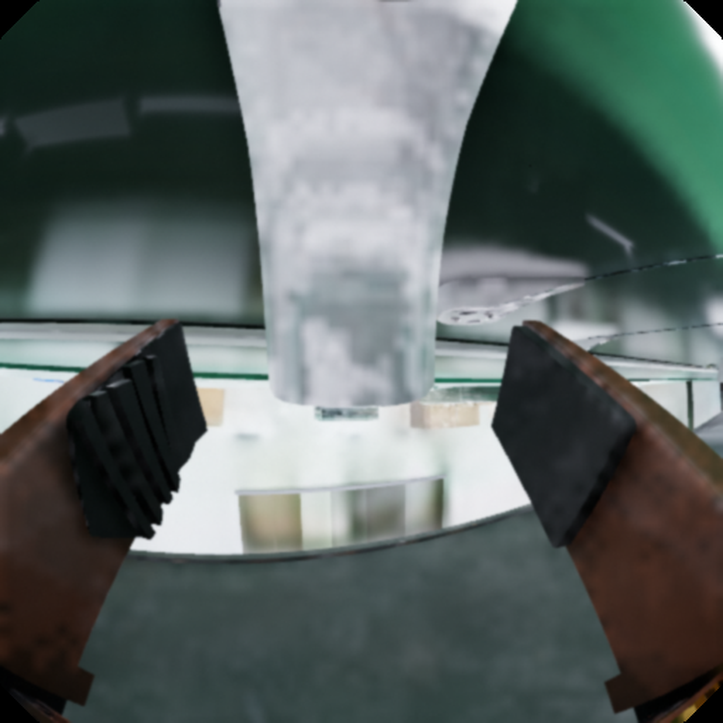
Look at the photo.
Range to pixel <184, 264>? A rough figure will do. Answer in a sentence.
Answer: Seen from the camera, pixel <184, 264> lies at a depth of 6 inches.
Does pixel <314, 28> appear closer to the camera than the white curved shell seen at <329, 259> in this picture?
Answer: Yes.
Is the distance from the camera to pixel <276, 596> smaller than the distance from the camera to pixel <564, 124>?
Answer: No.
Estimate depth: pixel <384, 566>. A rough figure will do. Tell me briefly.
Answer: The distance between the lens and pixel <384, 566> is 25 inches.
Range to pixel <414, 380>? A rough figure will do. Tell me briefly.
Answer: The camera is separated from pixel <414, 380> by 3 inches.
From where this photo was taken, how far away is pixel <590, 609>? A rough figure will do. Answer in a sentence.
Answer: By my estimate, pixel <590, 609> is 14 inches from the camera.
Determine the distance from the white curved shell seen at <329, 259> to pixel <590, 609>. A rough figure will do. Answer in a sentence.
Answer: Taking depth into account, the white curved shell seen at <329, 259> and pixel <590, 609> are 25 inches apart.
